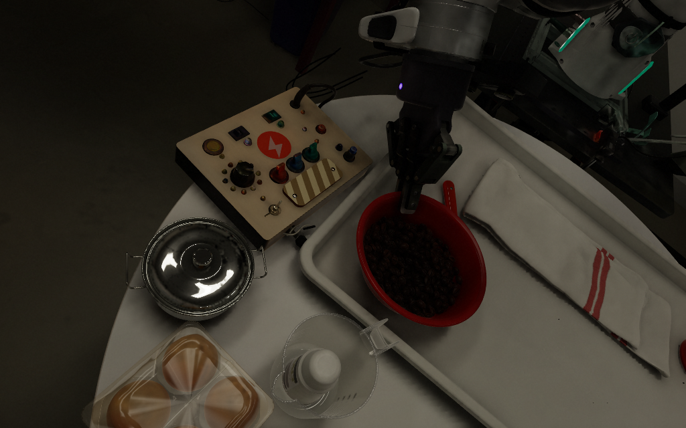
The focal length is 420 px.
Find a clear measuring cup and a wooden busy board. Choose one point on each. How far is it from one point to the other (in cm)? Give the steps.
Clear measuring cup: at (323, 334), depth ≈ 39.6 cm
Wooden busy board: at (307, 154), depth ≈ 50.8 cm
Offset across the image ≈ 18.7 cm
Depth offset = 50.8 − 39.6 = 11.2 cm
Distance = √(offset across the image² + depth offset²) = √(18.7² + 11.2²) = 21.8 cm
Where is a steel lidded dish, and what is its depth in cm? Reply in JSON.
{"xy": [177, 313], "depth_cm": 36.1}
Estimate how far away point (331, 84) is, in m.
1.77
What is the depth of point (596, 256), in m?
0.64
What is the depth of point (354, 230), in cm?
51.4
